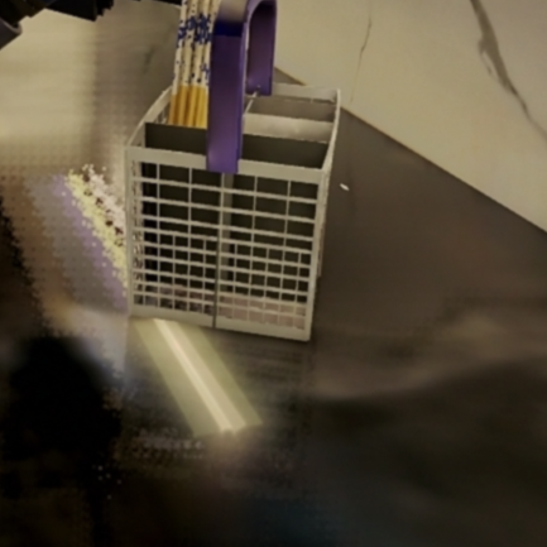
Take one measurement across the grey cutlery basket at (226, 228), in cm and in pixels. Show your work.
Real size: about 13.8 cm
Opposite edges: (127, 143), (330, 166)
Size in the image = sqrt((330 - 127)^2 + (166 - 143)^2) = 204 px
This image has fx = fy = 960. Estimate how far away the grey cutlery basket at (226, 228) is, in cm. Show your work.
Depth = focal length * real size / size in the image = 960 * 13.8 / 204 = 64.9 cm
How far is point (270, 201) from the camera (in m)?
0.683
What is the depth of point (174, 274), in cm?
65.5
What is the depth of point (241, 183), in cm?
68.4
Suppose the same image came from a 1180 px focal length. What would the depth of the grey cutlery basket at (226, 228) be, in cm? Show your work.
Depth = focal length * real size / size in the image = 1180 * 13.8 / 204 = 79.8 cm
